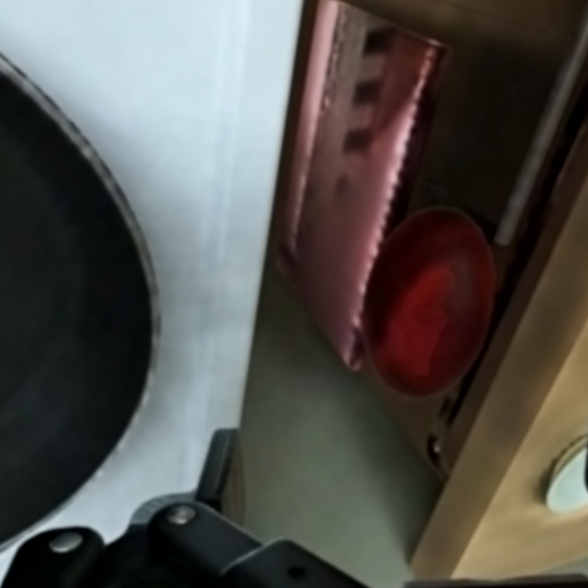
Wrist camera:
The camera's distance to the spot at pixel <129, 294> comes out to 0.19 m.
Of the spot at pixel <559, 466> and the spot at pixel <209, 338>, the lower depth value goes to the spot at pixel <209, 338>.
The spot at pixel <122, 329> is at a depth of 0.20 m.
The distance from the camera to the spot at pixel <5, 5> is 0.17 m.
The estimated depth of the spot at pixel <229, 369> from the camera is 0.27 m.
